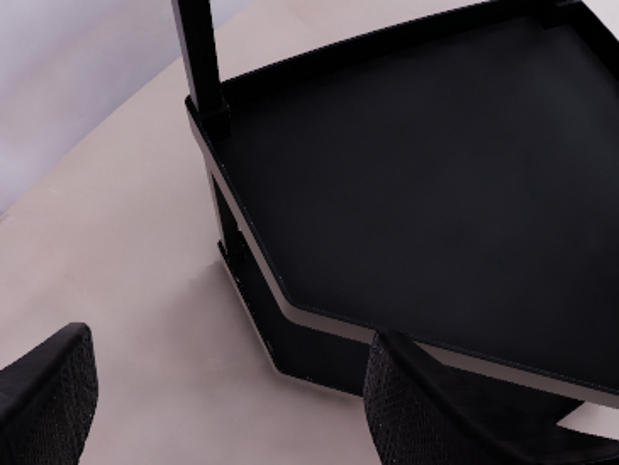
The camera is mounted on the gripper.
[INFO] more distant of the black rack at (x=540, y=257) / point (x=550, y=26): Point (x=550, y=26).
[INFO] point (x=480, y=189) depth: 21.3 cm.
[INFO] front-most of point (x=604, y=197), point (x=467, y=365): Point (x=467, y=365).
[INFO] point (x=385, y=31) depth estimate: 22.2 cm.
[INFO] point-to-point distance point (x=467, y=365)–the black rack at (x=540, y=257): 6.0 cm.
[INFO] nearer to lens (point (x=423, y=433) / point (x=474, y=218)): Point (x=423, y=433).
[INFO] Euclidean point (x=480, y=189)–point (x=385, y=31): 8.1 cm.
